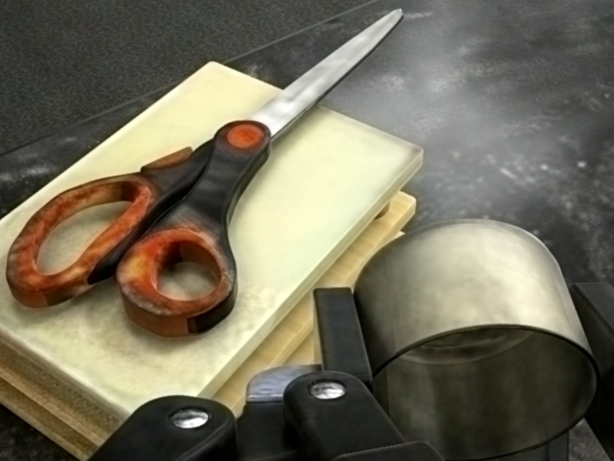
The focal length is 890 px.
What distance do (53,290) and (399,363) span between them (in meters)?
0.147

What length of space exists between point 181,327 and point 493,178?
0.202 metres

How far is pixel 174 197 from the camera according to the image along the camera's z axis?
32.1 centimetres

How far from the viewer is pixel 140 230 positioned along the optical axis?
1.011 ft

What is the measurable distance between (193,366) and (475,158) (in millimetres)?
213

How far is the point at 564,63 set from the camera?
49.5 centimetres

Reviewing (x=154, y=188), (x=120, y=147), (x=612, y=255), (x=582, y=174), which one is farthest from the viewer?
(x=582, y=174)

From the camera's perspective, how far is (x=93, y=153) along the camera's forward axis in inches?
13.88

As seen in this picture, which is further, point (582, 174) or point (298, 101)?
point (582, 174)

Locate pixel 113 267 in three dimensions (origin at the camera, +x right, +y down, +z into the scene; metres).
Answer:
(-0.064, 0.012, 0.297)

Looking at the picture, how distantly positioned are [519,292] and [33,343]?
18.9 centimetres

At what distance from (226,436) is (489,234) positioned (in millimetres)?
63

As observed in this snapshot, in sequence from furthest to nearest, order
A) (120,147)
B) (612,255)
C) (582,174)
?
(582,174) > (612,255) > (120,147)

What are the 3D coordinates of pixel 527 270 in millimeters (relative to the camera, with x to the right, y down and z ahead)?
(37, 7, 150)

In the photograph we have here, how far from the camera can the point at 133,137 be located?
35.9cm

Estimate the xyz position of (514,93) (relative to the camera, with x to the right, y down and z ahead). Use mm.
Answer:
(111, -73, 476)

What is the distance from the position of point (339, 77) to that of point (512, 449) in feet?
0.759

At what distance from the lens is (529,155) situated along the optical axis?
44.0cm

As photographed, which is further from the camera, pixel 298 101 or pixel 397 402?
pixel 298 101

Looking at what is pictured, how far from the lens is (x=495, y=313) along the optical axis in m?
0.141

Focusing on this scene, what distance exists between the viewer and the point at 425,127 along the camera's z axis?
0.457 m

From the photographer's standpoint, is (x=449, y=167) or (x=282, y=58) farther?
(x=282, y=58)

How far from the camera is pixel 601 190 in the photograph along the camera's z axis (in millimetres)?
422
